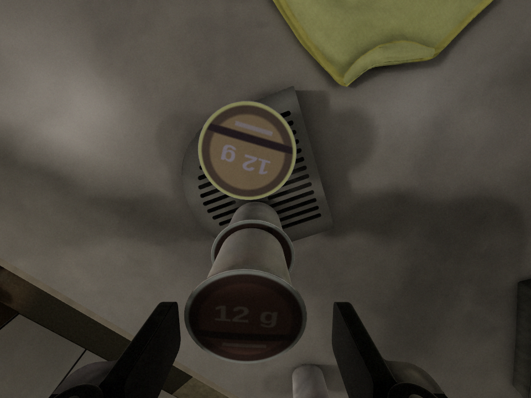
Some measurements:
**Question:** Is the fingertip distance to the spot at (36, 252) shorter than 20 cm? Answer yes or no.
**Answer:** No

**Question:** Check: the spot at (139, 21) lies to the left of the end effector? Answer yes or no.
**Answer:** Yes

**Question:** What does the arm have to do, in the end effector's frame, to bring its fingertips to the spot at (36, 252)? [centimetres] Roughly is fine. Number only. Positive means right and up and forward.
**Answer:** (-21, -2, 12)

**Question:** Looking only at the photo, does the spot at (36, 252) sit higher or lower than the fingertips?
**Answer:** Higher

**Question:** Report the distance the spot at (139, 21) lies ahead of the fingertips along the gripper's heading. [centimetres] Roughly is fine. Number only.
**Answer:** 8

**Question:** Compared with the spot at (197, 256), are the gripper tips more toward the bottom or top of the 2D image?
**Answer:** Bottom

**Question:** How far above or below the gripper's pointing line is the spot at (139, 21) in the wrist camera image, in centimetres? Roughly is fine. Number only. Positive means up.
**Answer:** 16

